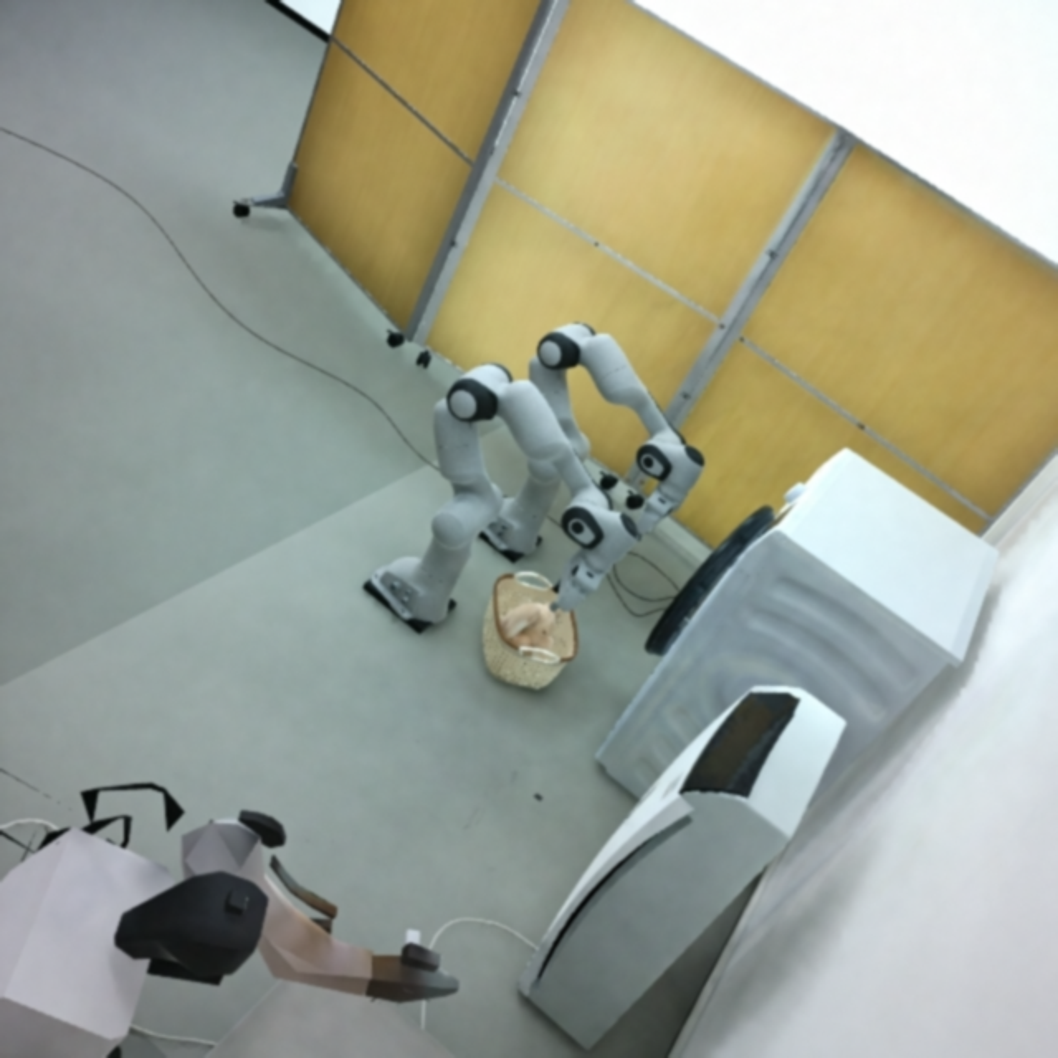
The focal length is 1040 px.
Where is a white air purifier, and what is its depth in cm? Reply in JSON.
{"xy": [595, 931], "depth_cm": 191.3}
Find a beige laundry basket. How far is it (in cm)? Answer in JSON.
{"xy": [511, 671], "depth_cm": 270.2}
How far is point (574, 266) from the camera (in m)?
3.399
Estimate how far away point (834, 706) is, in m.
2.256
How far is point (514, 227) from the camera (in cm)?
342.7
